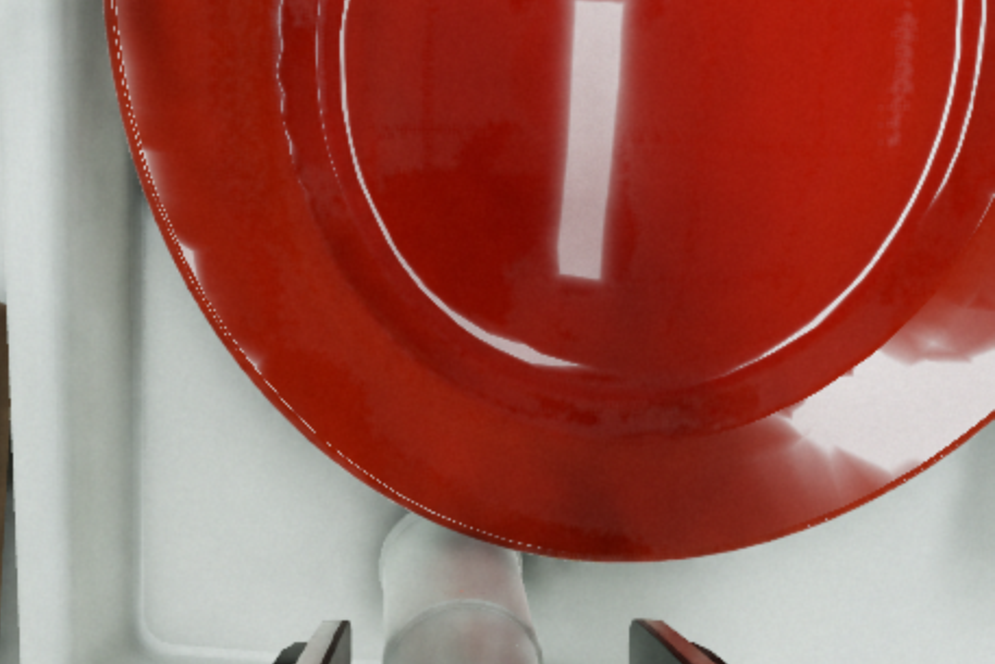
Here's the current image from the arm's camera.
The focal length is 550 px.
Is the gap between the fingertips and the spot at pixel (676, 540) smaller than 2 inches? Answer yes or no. No
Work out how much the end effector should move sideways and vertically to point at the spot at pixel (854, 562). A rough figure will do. 5 inches to the right, 0 inches up
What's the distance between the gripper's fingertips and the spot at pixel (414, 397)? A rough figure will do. 3 inches
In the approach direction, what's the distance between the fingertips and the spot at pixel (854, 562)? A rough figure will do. 2 inches
